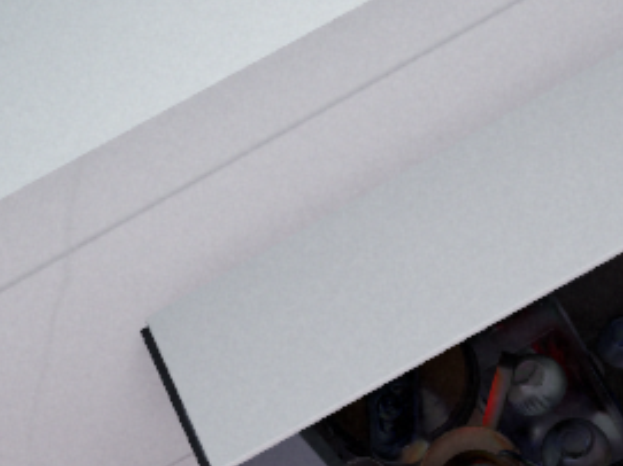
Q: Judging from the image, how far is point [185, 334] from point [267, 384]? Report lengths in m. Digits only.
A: 0.09
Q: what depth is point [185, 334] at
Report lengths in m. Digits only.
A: 1.28
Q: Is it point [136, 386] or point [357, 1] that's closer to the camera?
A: point [357, 1]
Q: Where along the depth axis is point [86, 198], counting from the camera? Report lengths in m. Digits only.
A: 1.14
